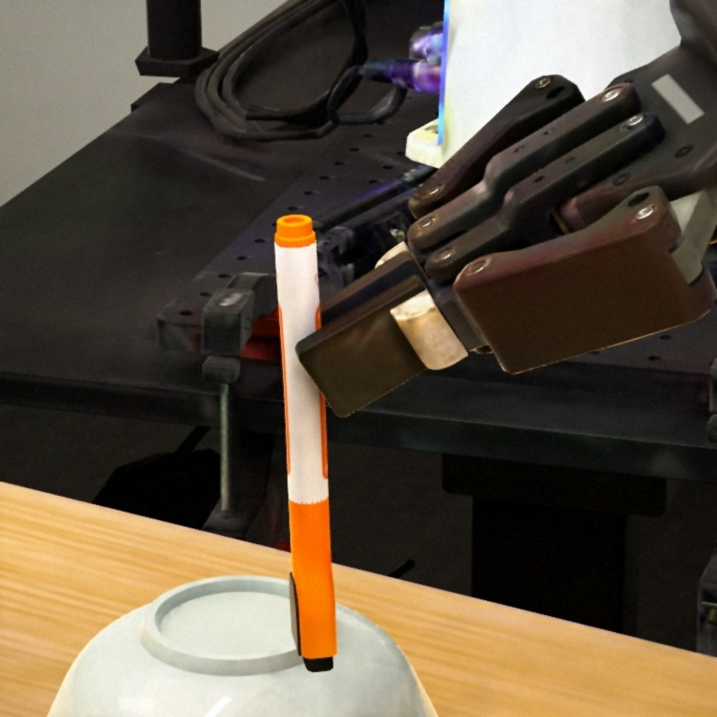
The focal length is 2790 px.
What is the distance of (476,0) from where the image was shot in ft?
4.028

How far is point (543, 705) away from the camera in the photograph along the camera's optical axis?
0.887m

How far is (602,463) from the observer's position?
110.1 cm

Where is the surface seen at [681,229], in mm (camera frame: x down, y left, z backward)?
(-30, -75, -653)

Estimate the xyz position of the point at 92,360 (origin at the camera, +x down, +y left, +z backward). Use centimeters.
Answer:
(0.1, 11.2, -117.8)

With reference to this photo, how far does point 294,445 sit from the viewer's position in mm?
713

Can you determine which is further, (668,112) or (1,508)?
(1,508)

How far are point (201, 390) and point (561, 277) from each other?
0.503m

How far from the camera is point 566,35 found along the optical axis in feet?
3.905

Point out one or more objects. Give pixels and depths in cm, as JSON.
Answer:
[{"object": "marker", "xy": [298, 389], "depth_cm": 70.7}]

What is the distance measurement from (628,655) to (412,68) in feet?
1.465

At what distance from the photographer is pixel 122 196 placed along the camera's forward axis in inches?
54.82

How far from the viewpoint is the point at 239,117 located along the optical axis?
149.3 cm

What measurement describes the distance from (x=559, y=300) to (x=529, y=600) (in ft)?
1.924

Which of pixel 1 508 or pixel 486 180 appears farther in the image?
pixel 1 508

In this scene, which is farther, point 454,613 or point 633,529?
point 633,529

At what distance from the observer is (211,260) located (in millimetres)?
1300
